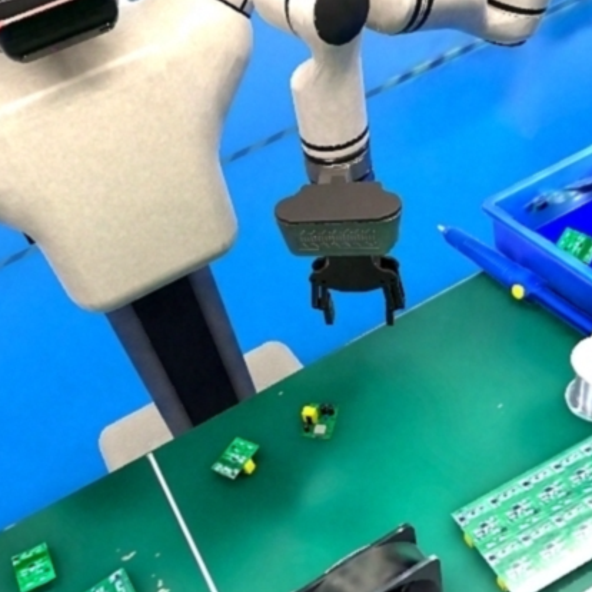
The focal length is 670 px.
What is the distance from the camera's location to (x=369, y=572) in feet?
1.638

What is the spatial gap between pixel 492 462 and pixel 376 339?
0.733 ft

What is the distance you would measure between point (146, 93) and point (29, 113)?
0.105m

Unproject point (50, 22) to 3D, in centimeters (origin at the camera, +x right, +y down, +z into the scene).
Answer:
(-18.6, -20.6, 52.5)

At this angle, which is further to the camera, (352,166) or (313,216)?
(352,166)

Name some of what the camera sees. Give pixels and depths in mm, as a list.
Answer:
- black fan (363, 585): 492 mm
- circuit board (239, 456): 728 mm

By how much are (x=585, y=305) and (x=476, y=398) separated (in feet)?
0.584

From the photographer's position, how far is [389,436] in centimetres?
73.1

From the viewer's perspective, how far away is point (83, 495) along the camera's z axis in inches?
29.62

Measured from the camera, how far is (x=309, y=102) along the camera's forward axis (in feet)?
1.748

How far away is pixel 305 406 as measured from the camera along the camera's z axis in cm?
76.3

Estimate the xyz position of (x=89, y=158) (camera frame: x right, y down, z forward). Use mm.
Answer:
(-193, -127, 633)

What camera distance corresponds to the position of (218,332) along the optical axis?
3.500 feet

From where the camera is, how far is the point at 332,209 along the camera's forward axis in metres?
0.520

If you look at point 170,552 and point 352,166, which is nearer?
point 352,166

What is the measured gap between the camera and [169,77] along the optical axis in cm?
63.2

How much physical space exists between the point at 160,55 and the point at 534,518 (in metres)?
0.546

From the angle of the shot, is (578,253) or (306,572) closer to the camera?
(306,572)
